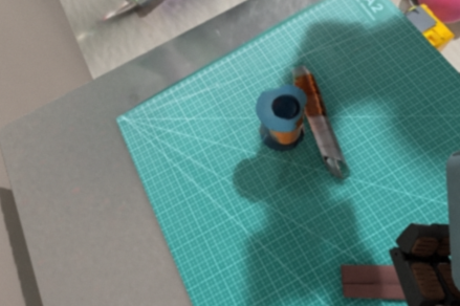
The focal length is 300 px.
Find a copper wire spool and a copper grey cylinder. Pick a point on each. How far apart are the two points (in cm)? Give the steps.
Copper wire spool: at (284, 101), depth ≈ 36.1 cm
Copper grey cylinder: at (328, 153), depth ≈ 37.4 cm
Offset across the image ≈ 8.4 cm
Depth offset = 37.4 - 36.1 = 1.3 cm
Total distance = √(offset across the image² + depth offset²) = √(8.4² + 1.3²) = 8.5 cm
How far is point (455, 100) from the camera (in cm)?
40.3
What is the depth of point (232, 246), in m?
0.37
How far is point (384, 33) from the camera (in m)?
0.45
